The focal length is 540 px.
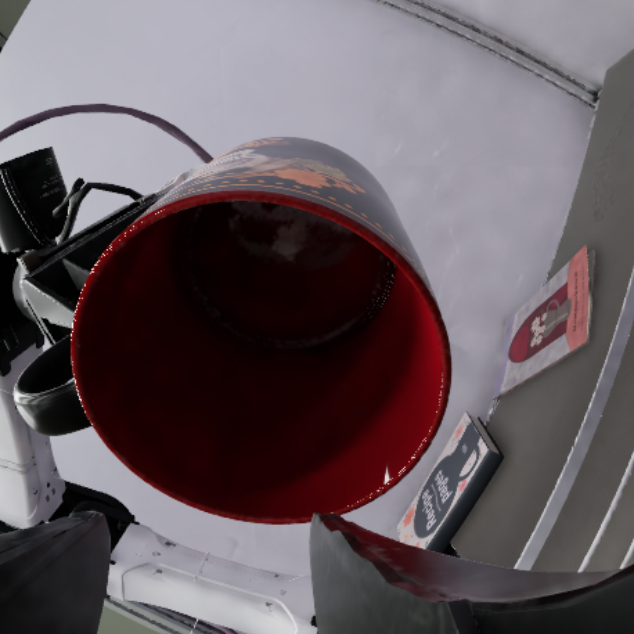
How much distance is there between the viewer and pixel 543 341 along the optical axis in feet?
1.99

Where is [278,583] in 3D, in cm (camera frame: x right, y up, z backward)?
(-2.8, -23.5, -43.8)

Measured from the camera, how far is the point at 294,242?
0.23 meters

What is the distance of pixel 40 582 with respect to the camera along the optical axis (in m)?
0.07

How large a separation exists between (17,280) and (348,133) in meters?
0.56

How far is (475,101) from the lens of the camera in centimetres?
77.5

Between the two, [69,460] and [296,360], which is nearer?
[296,360]

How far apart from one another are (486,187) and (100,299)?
73.1cm

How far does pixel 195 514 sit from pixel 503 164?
0.70 m

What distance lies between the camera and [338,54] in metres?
0.76

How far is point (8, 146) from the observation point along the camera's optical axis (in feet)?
2.42

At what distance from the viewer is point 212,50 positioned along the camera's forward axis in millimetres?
754

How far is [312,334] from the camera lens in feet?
0.82

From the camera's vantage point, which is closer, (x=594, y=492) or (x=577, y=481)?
(x=594, y=492)

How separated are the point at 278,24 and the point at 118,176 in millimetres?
345

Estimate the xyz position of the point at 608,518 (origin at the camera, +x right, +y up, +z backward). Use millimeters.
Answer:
(169, -112, -265)

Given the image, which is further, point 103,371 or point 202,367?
point 202,367
